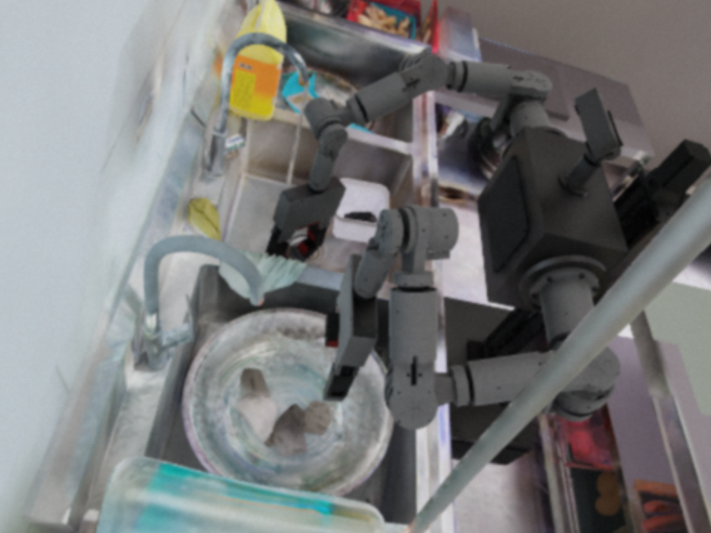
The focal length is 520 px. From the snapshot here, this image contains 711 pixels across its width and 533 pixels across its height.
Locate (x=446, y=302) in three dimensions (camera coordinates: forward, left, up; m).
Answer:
(1.837, -0.321, -0.126)

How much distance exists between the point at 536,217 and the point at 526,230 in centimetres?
3.7

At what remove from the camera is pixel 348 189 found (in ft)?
5.63

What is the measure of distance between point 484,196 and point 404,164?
0.45 metres

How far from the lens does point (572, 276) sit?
98.2 centimetres

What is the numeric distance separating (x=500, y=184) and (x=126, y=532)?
0.98 m

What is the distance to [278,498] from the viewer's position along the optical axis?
794 mm

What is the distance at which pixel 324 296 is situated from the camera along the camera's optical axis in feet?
4.24

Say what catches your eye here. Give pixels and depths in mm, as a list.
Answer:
- grey tap (156, 349): 989 mm
- yellow-green cloth (208, 217): 1264 mm

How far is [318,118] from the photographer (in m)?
1.18

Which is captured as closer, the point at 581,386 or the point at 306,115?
the point at 581,386

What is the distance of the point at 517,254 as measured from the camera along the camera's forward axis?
105.7 cm

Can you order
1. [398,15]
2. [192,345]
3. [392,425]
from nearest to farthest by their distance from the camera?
[392,425] → [192,345] → [398,15]

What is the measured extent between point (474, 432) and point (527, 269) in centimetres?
71.4

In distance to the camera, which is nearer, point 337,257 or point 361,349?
point 361,349

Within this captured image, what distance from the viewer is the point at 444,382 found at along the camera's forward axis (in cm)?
83.8

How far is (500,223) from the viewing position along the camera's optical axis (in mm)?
1157

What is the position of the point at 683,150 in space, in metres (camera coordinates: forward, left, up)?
(0.993, -0.627, 0.221)
